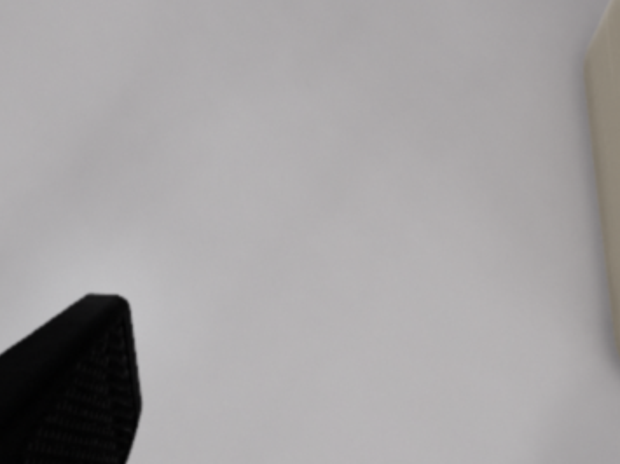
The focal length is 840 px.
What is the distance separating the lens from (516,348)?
0.416 meters

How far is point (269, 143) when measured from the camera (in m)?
0.444

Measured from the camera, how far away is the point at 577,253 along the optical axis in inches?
16.85

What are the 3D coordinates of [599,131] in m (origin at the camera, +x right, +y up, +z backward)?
(0.149, 0.052, -0.420)

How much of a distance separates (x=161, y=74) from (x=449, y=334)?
0.202 meters

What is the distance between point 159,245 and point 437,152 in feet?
0.492

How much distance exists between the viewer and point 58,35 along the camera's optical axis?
46.0cm

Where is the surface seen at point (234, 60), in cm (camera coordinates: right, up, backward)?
(-3.9, 9.1, -45.7)

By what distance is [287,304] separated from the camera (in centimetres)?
42.2

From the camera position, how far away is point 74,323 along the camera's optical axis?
0.109 metres

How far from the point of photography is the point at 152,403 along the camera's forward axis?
41.1 centimetres

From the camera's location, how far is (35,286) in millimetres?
426

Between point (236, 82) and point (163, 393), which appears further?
point (236, 82)

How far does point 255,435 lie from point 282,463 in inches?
0.71

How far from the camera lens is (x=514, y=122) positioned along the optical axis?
447 millimetres

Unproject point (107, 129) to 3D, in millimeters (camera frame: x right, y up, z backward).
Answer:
(-102, 52, -447)

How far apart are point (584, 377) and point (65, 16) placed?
1.077 ft

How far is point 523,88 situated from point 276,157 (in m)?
0.139
